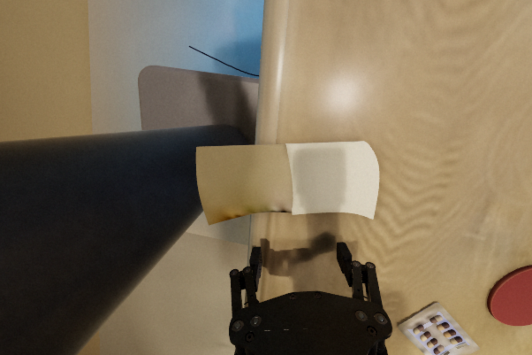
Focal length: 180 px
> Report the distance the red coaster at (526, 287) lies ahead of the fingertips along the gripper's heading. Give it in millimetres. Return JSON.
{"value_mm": 18}
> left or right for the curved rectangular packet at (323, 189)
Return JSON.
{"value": "right"}
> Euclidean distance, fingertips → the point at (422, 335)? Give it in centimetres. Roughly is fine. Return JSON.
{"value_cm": 22}
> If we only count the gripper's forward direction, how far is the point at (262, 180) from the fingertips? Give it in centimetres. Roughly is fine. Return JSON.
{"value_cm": 2}
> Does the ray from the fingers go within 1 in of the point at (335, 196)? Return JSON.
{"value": false}
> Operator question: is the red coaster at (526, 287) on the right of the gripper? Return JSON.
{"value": true}
